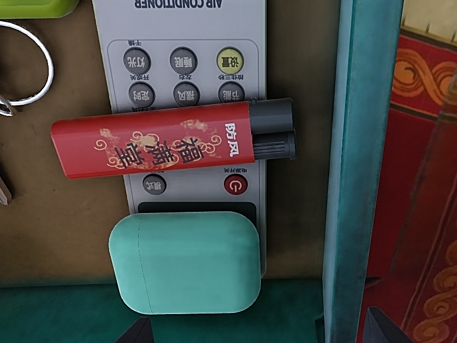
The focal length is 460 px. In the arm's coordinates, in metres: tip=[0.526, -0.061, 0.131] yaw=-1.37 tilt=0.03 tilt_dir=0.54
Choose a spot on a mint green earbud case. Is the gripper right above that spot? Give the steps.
Mint green earbud case: at (214, 254)
Where the gripper would land: (260, 229)
Error right in the picture ≈ -0.017 m
Error up in the picture ≈ 0.003 m
Picture right, in the arm's axes = (cos(yaw), sin(yaw)) = (cos(-1.37), sin(-1.37)) = (0.199, -0.980)
Picture up, in the arm's axes = (-sin(yaw), cos(yaw)) = (0.980, 0.199)
Move = error right × picture right + error up × picture up = -0.017 × (0.199, -0.980) + 0.003 × (0.980, 0.199) = (0.000, 0.017) m
New position = tip + move = (0.526, -0.061) + (0.000, 0.017) = (0.526, -0.044) m
Length of the move = √(0.000² + 0.017²) = 0.017 m
Lined up (within 0.02 m)? 0.017 < 0.02, so yes
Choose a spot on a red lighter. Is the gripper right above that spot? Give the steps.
Red lighter: at (129, 137)
Where the gripper would land: (260, 229)
Error right in the picture ≈ -0.043 m
Error up in the picture ≈ 0.043 m
Picture right, in the arm's axes = (cos(yaw), sin(yaw)) = (cos(-1.37), sin(-1.37)) = (0.199, -0.980)
Picture up, in the arm's axes = (-sin(yaw), cos(yaw)) = (0.980, 0.199)
Move = error right × picture right + error up × picture up = -0.043 × (0.199, -0.980) + 0.043 × (0.980, 0.199) = (0.034, 0.051) m
New position = tip + move = (0.526, -0.061) + (0.034, 0.051) = (0.560, -0.010) m
Length of the move = √(0.034² + 0.051²) = 0.061 m
Lined up (within 0.02 m)? 0.061 ≥ 0.02, so no
